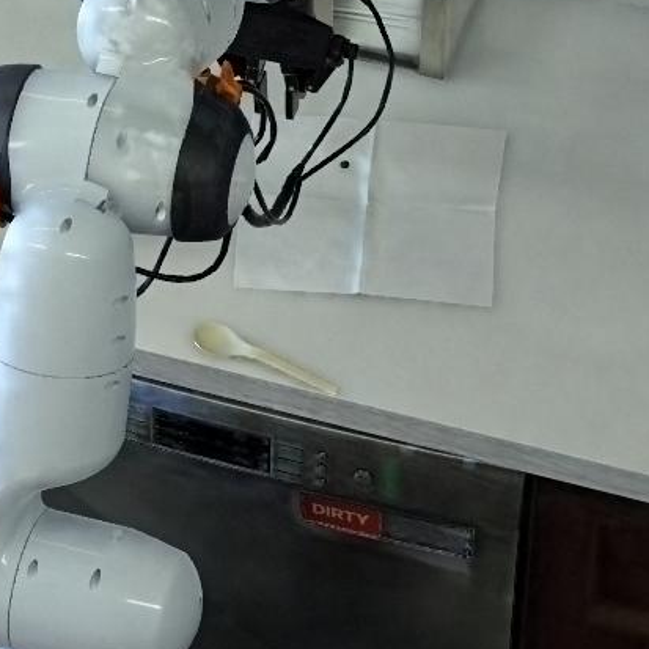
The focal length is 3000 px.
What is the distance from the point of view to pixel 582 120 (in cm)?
293.7

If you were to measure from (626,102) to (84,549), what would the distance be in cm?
97.2

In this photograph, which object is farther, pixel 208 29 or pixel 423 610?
pixel 423 610

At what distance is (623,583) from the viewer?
279.4 cm

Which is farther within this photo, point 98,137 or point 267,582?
point 267,582

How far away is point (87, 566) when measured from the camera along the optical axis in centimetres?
218.7

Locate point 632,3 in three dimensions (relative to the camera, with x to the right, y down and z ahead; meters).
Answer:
(0.313, -0.326, 3.047)

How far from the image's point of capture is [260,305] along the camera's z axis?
2.778m

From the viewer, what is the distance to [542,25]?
3.026 metres

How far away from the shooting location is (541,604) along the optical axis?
285.7cm

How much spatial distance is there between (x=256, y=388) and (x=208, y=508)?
19.5cm

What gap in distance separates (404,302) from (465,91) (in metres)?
0.286

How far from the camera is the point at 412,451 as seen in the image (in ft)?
8.951

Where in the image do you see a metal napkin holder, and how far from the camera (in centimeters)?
(437,21), 291.7 centimeters

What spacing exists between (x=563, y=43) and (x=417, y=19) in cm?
16.3

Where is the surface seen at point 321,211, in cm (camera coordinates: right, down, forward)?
(-0.3, -10.8, 285.2)

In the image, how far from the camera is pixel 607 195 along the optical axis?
2.870 meters
